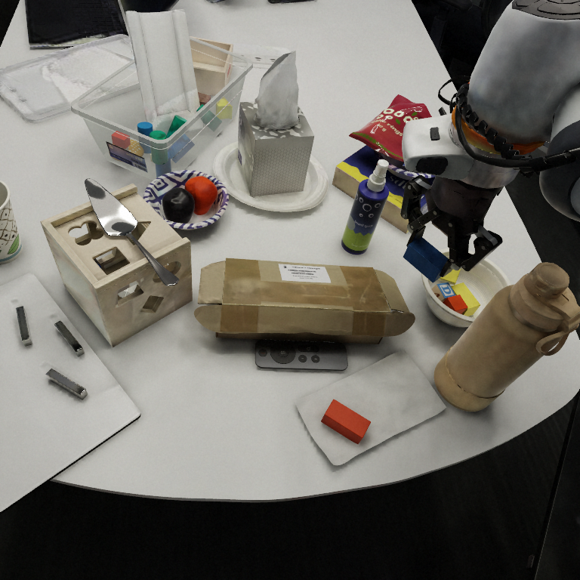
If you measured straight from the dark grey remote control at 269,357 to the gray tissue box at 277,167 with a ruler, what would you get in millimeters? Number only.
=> 370
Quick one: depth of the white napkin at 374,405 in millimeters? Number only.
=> 695
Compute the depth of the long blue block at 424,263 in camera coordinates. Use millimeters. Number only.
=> 670
